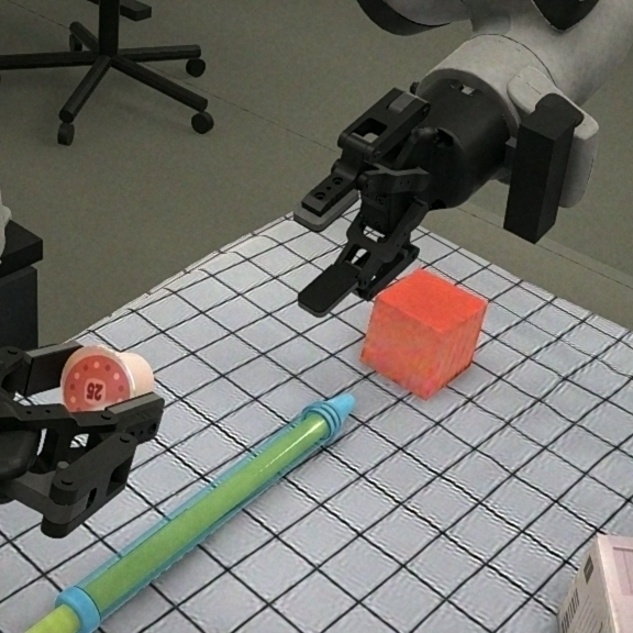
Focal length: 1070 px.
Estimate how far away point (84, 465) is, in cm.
45.2
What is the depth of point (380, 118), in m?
0.634
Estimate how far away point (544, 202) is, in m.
0.689
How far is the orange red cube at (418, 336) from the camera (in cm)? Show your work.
Physical size ≈ 9.8 cm
Endpoints: (395, 383), (448, 281)
Size in the image = √((448 - 395)² + (383 - 281)²) = 115 px
Depth = focal length · physical size / size in the image = 1070 · 9.8 / 115 = 91.2 cm
